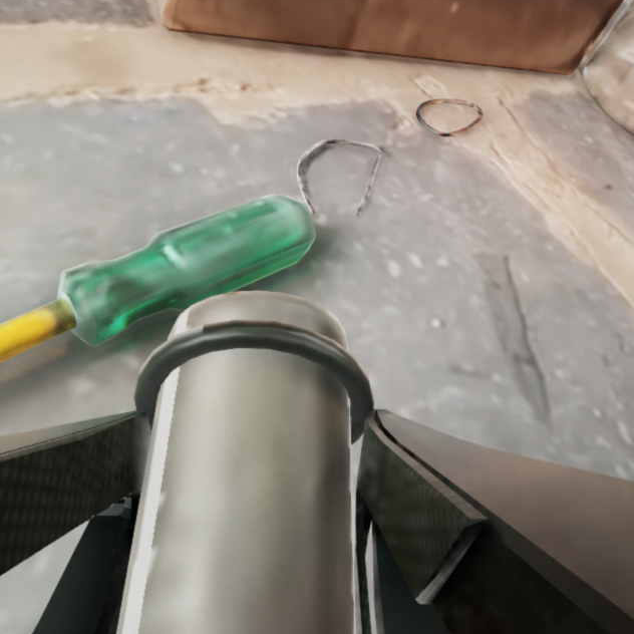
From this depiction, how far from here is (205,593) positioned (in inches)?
2.58

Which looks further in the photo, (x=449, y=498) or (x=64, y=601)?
(x=64, y=601)

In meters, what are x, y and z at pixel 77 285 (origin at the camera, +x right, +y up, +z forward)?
(-0.064, 0.009, 0.171)

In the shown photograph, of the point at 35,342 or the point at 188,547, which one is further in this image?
the point at 35,342

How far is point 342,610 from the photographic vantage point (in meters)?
0.071

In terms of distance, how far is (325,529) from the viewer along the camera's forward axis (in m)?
0.073

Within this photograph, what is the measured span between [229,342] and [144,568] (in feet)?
0.085

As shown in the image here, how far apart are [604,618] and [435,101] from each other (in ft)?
1.092

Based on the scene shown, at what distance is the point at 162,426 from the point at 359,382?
2.5 cm

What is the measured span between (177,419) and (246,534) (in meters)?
0.017

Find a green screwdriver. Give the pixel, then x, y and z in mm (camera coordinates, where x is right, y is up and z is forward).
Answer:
(167, 271), at (-44, 14, 186)

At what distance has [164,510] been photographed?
0.072 m

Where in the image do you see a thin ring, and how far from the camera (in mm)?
(343, 371), 82 mm

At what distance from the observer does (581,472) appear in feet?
0.151

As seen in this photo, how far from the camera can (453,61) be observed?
0.360 meters

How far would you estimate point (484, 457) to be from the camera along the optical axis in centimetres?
5.3

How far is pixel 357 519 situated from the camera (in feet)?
0.276

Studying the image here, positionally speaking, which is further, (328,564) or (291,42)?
(291,42)

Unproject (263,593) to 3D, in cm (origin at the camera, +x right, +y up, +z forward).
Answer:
(-0.5, -2.7, 6.6)
